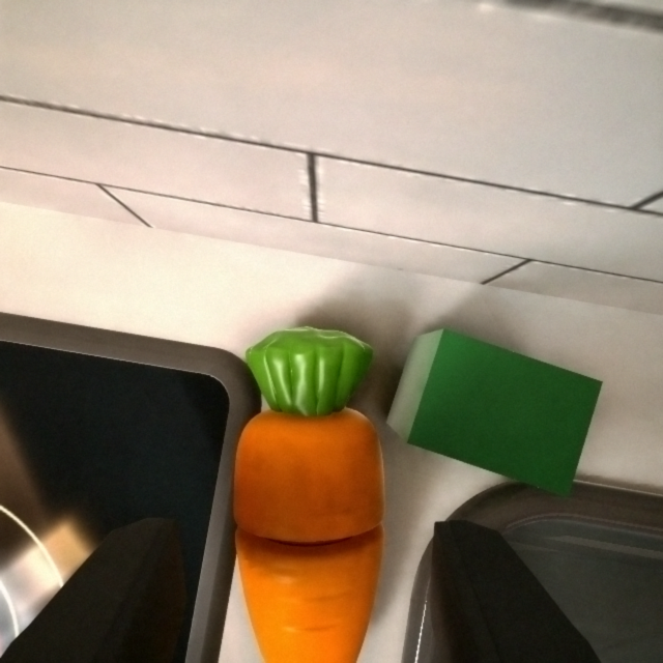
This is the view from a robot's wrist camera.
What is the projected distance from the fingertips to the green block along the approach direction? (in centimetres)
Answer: 1.8 cm.
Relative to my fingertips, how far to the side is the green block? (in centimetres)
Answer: 3.2 cm to the right.
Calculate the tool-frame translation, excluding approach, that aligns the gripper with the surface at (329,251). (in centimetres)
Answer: 0.4 cm to the right / 5.2 cm up.
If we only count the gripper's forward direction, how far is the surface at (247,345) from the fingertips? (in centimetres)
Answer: 5.6 cm.
